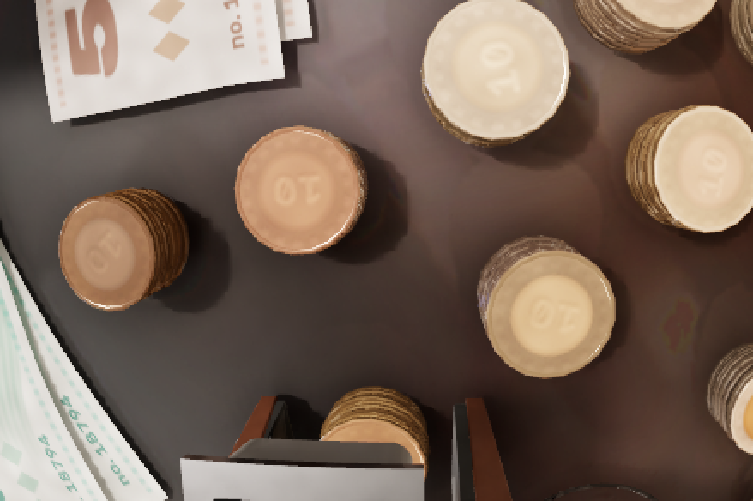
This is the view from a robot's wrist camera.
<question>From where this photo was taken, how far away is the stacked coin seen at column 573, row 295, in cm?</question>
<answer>The depth is 12.1 centimeters.</answer>
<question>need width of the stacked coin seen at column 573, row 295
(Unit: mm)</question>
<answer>My estimate is 28 millimeters.</answer>
